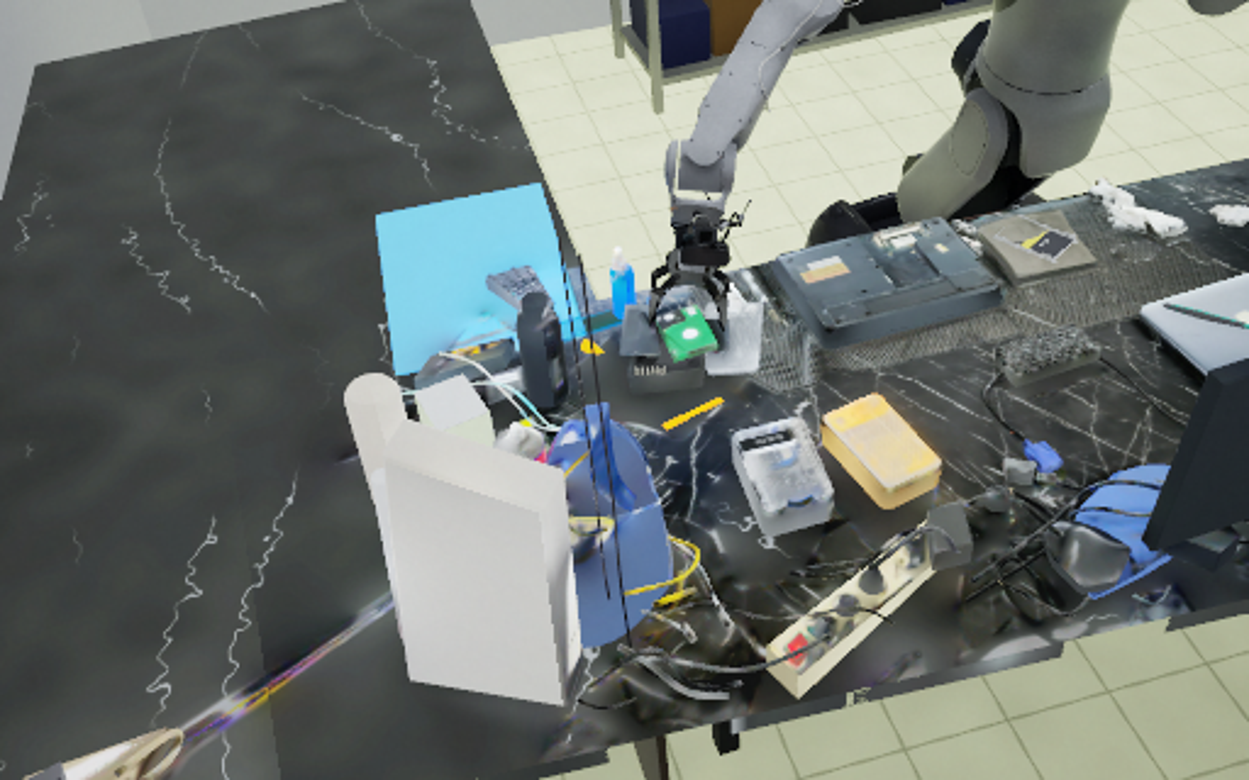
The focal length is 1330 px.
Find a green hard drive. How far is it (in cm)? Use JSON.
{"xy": [681, 325], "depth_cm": 197.5}
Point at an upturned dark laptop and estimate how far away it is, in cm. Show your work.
Pixel: (933, 262)
Endpoints: (794, 304), (980, 258)
Size in pixels = √((980 − 794)² + (304 − 258)²) = 192 px
Real size ≈ 30.4 cm
Distance from the camera = focal length × real size ÷ size in pixels = 1330 × 30.4 ÷ 192 = 210.6 cm
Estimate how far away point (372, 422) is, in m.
1.69
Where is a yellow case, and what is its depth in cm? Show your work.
Pixel: (859, 422)
Endpoints: (853, 475), (907, 426)
Size in pixels = √((907 − 853)² + (475 − 426)²) = 73 px
Real size ≈ 10.3 cm
Distance from the camera = focal length × real size ÷ size in pixels = 1330 × 10.3 ÷ 73 = 187.7 cm
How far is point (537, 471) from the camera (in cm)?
133.1
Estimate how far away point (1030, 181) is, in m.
2.75
